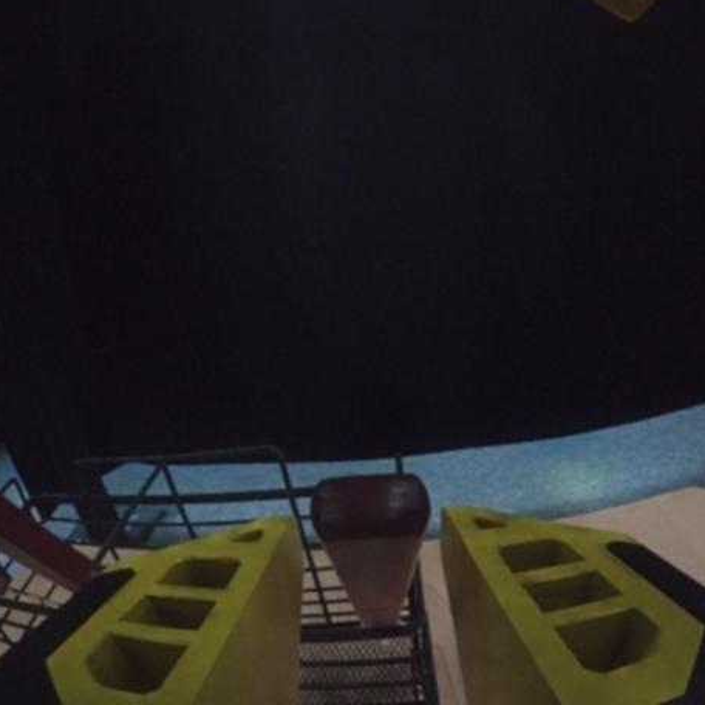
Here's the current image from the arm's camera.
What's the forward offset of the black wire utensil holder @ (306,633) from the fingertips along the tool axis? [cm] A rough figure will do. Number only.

1

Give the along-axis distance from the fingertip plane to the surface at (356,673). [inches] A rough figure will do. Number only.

3

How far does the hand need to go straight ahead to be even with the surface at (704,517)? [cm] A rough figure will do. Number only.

13

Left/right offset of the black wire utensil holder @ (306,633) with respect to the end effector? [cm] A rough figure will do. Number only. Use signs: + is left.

+2

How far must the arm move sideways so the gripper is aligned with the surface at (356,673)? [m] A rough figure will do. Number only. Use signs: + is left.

+0.01

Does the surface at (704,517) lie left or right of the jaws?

right

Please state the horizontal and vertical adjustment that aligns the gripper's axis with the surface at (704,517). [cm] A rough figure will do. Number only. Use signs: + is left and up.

[-25, -16]

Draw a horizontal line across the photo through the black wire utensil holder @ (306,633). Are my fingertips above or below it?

above

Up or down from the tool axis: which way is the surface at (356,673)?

down

